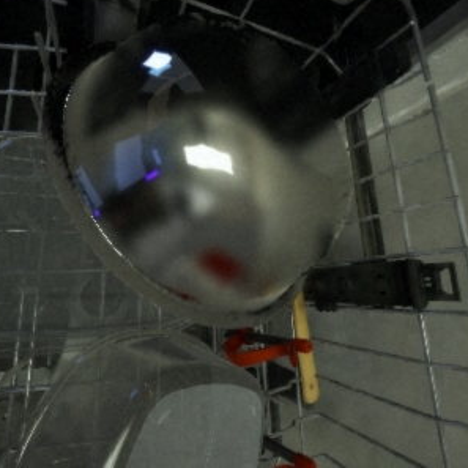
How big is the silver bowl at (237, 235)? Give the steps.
Physical span ~ 23.2 cm
Edges: (135, 34), (276, 316)
Apparent span = sqrt((276 - 135)**2 + (316 - 34)**2) = 315 px
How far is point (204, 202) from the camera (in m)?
0.160
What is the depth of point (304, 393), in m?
0.334
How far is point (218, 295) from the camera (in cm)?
20.1
